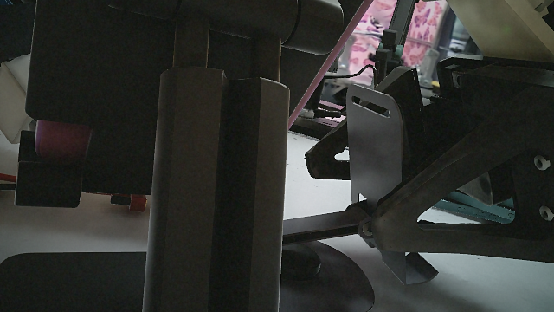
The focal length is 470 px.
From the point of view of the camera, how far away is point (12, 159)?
0.276 m

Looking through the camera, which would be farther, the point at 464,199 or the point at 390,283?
the point at 464,199

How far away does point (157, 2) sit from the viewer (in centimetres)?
8.4

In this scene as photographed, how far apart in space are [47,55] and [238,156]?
4.9 centimetres

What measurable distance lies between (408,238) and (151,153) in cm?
9.7

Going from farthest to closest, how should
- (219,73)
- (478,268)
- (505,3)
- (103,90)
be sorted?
1. (478,268)
2. (505,3)
3. (103,90)
4. (219,73)

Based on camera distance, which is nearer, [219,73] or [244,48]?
[219,73]

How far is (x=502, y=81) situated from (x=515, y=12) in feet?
0.091

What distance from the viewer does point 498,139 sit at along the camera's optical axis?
16.2 centimetres

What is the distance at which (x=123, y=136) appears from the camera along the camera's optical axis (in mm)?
127

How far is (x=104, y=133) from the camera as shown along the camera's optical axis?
124mm

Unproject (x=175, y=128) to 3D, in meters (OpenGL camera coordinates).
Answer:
(-0.018, 0.005, -0.083)

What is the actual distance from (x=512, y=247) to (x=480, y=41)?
109 millimetres

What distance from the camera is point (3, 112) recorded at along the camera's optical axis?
0.595ft

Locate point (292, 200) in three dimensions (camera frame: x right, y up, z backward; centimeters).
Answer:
(1.0, -3.0, -32.3)

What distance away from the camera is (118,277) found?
0.161m

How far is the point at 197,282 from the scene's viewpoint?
8.2 centimetres

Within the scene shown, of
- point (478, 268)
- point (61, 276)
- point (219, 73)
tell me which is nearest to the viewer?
point (219, 73)

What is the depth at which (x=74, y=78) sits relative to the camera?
0.109m

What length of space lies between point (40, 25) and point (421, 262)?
0.587 feet

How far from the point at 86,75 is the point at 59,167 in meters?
0.033

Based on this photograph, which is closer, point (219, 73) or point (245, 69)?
point (219, 73)

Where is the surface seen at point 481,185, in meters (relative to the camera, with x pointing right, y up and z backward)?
(0.102, -0.014, -0.234)
